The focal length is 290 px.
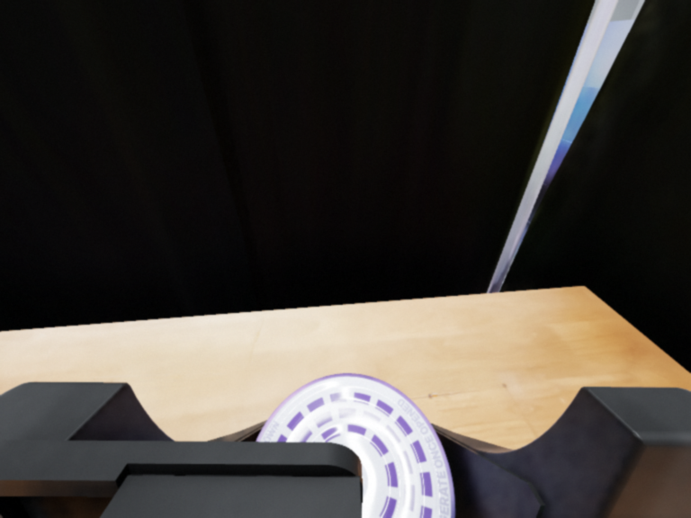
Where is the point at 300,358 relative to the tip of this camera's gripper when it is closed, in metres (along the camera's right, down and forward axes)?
(-0.053, 0.034, 0.202)

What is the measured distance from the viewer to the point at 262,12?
0.446 m

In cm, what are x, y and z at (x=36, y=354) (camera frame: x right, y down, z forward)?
(-36.6, 11.3, 34.5)

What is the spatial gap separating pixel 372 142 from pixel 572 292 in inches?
16.72

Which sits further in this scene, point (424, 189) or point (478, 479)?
point (424, 189)

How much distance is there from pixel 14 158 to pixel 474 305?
78.7cm

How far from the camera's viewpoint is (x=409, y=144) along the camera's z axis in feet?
1.889

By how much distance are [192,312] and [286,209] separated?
34.6 cm

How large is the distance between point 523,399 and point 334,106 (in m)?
0.518

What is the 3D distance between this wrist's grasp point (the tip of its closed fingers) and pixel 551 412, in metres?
0.274

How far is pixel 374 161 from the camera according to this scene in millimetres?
582

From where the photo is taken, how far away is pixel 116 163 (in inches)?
19.84

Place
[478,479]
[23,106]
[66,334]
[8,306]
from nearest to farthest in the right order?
[478,479] < [66,334] < [23,106] < [8,306]

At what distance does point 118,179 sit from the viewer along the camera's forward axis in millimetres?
522

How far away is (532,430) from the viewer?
287 millimetres

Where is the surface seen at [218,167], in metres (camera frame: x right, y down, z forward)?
(-0.212, -0.152, 0.487)

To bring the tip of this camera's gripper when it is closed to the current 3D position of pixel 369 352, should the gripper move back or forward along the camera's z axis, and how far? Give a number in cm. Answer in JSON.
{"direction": "forward", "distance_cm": 21.1}

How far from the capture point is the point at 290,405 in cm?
10.4

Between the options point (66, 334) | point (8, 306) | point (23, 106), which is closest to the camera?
point (66, 334)

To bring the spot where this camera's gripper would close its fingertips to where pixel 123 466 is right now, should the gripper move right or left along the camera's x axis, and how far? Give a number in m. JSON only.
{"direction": "left", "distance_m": 0.027}

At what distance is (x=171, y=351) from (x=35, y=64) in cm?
46.1

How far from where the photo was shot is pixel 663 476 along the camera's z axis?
4.4cm

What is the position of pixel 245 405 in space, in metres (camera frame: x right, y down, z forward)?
(-0.104, 0.151, 0.302)

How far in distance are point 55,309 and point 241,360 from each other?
2.193 feet

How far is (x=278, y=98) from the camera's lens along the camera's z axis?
514mm

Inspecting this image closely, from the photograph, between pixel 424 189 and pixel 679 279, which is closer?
pixel 679 279
